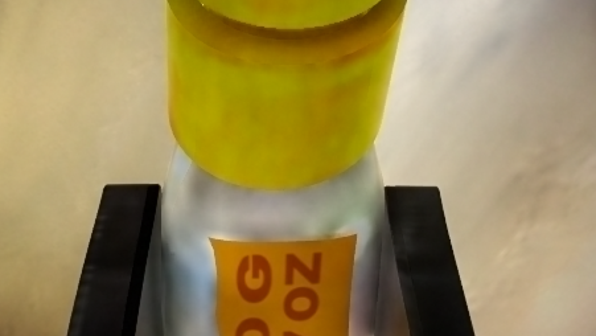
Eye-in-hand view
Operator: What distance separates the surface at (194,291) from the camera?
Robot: Around 11.5 centimeters
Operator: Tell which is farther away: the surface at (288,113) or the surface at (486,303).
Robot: The surface at (486,303)
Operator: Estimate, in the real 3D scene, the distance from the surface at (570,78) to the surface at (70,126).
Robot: Around 10.8 centimeters
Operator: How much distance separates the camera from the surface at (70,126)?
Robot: Around 21.5 centimeters
